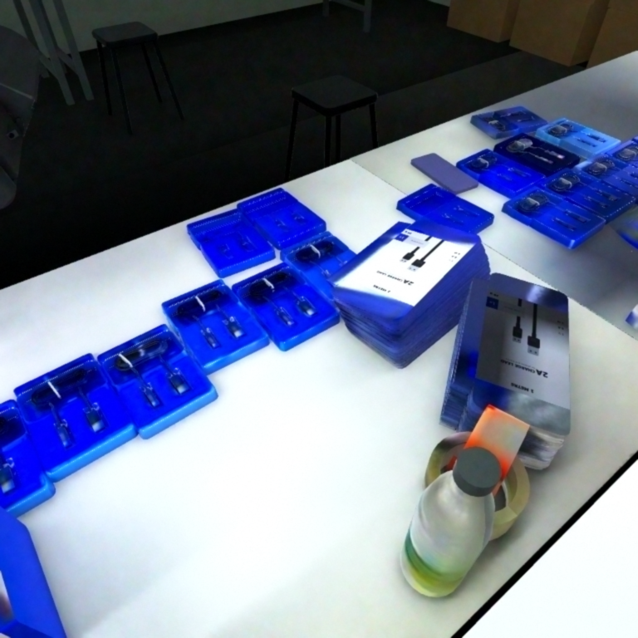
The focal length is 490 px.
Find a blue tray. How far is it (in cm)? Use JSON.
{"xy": [241, 253], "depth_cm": 78.6}
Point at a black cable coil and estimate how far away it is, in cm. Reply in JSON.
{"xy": [64, 381], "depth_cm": 61.6}
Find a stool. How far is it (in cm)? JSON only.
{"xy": [352, 95], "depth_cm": 196.6}
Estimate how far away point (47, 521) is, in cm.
50.6
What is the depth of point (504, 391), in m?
0.520
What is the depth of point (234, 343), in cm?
65.3
